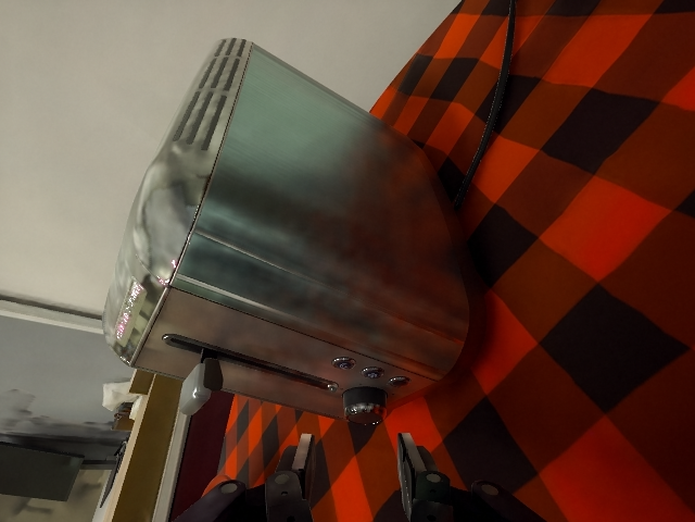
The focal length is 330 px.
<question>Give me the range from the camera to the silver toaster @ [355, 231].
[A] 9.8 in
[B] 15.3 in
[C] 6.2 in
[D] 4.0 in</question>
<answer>C</answer>
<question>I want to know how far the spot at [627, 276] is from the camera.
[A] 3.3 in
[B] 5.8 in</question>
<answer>B</answer>
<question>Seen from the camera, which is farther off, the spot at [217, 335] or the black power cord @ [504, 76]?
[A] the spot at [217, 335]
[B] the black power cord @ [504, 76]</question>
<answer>B</answer>
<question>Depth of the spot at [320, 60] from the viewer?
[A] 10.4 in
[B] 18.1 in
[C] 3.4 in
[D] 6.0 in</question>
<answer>B</answer>
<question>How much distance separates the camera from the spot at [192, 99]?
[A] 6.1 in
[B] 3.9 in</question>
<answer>A</answer>
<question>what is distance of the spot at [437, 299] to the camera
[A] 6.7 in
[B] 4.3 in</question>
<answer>A</answer>
